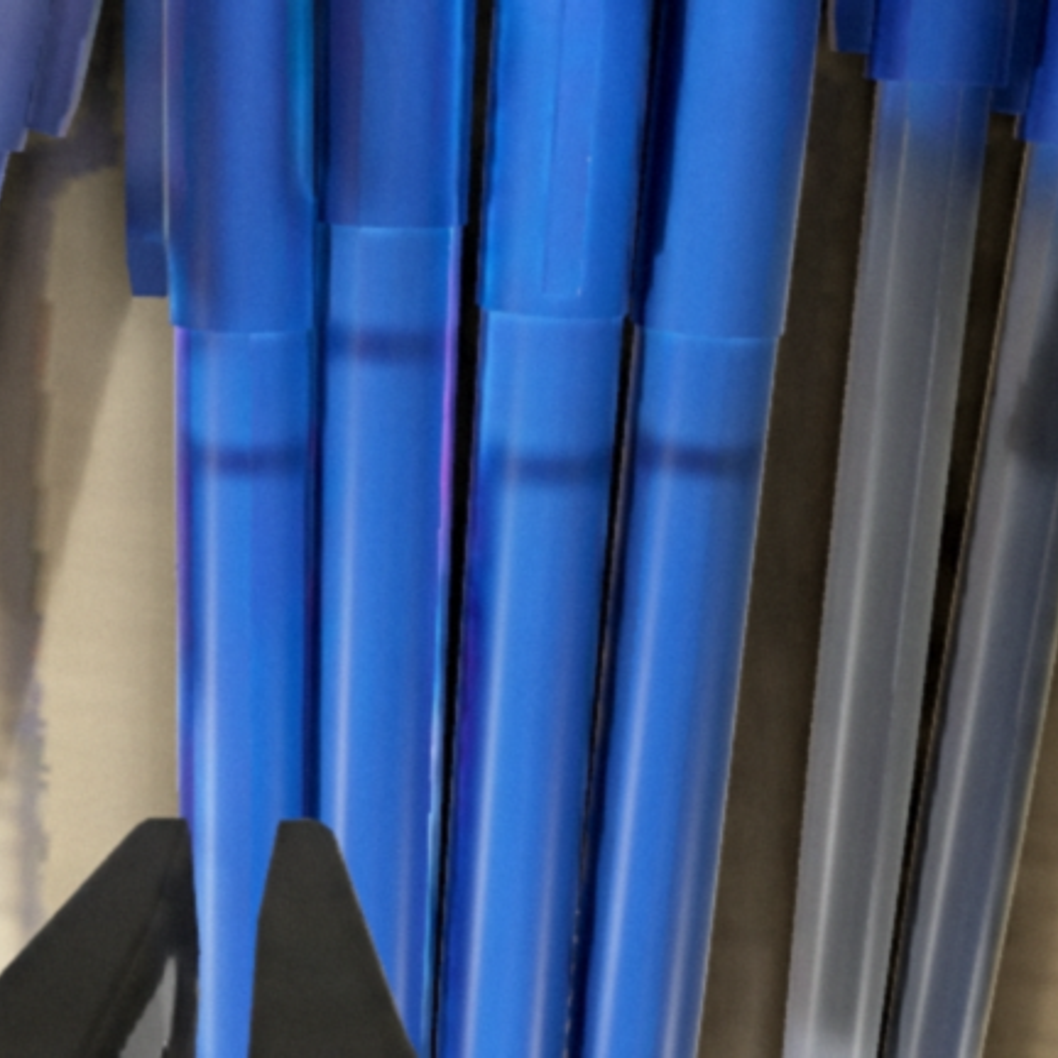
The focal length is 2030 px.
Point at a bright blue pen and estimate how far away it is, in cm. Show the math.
Pixel: (694, 133)
Edges: (617, 522), (756, 534)
Size in the image = √((756 - 617)² + (534 - 522)²) = 140 px
Actual size ≈ 1.2 cm
Depth = focal length × actual size / size in the image = 2030 × 1.2 / 140 = 17.4 cm
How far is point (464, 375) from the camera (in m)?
0.174
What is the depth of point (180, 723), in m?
0.172
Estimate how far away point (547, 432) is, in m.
0.163
